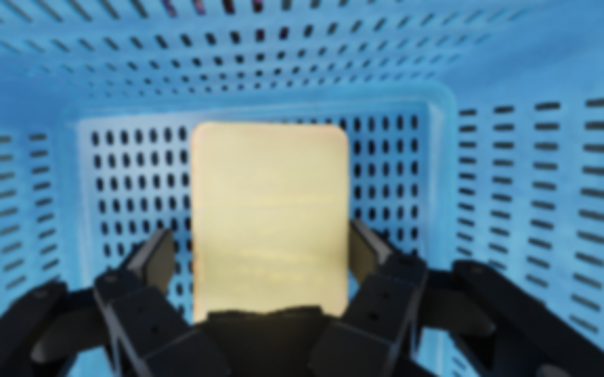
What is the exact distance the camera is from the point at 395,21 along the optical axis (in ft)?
0.314

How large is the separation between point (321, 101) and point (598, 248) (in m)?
0.114

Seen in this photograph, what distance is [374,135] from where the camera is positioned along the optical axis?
16.8 centimetres

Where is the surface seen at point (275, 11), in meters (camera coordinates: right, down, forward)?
(-0.008, -0.047, 0.077)

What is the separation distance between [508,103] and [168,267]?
0.526 ft

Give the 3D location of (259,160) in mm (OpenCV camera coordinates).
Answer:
(-21, -13, 131)

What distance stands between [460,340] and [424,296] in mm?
16

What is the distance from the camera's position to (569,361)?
0.076 metres

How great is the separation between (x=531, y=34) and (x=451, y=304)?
0.098 m

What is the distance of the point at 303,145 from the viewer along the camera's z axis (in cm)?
13.3

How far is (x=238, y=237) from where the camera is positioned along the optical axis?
5.40 inches

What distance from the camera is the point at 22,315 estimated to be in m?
0.078

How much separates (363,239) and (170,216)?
0.314 feet

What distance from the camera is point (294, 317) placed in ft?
0.280

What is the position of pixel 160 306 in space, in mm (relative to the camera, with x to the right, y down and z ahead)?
(-36, 29, 77)

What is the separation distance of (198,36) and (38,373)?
107 mm

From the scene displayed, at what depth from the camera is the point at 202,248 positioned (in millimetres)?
135

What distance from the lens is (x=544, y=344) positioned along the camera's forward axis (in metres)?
0.080
